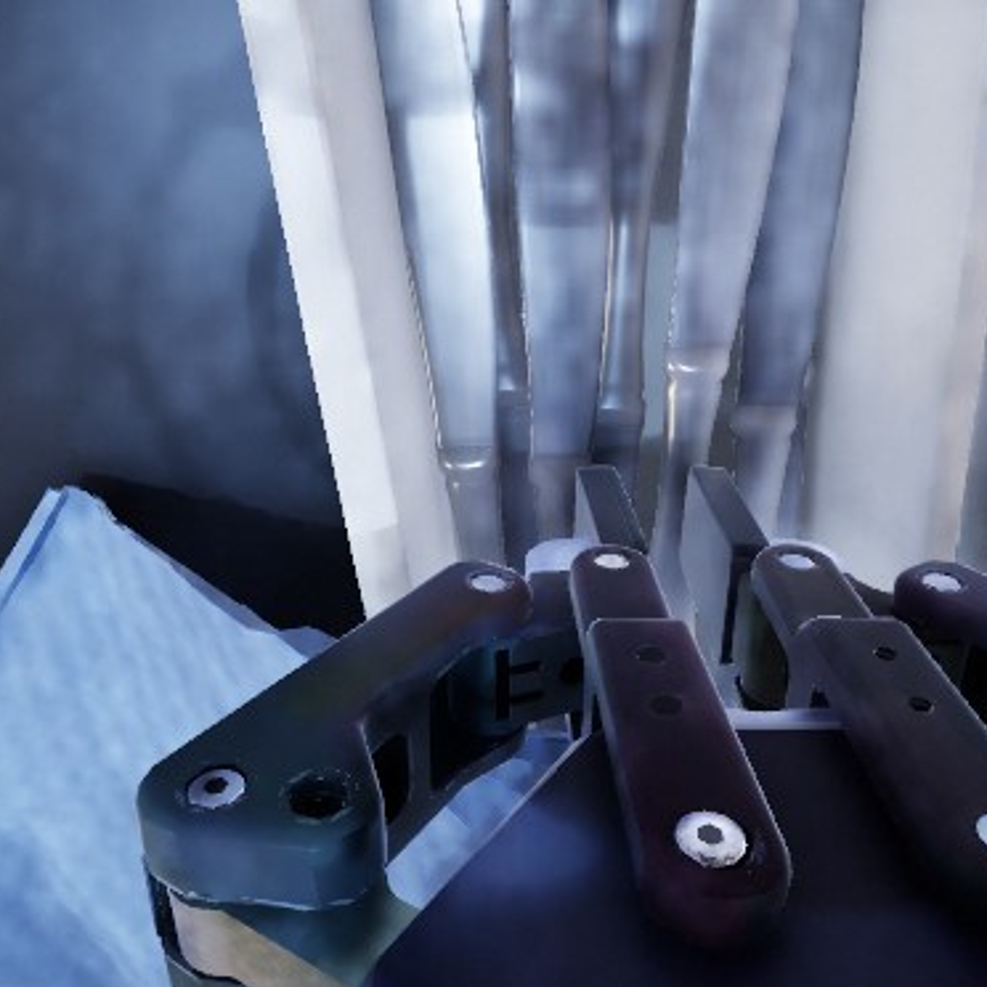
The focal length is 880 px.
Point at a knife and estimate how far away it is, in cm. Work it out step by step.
Position in the image: (423, 139)
Endpoints: (411, 287), (492, 276)
Apparent span = sqrt((492 - 411)^2 + (287 - 276)^2) = 82 px
Physical span ≈ 1.5 cm
Depth = focal length * physical span / apparent span = 880 * 1.5 / 82 = 16.1 cm
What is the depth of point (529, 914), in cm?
7.4
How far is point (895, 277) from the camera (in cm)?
14.6
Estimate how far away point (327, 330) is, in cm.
13.0
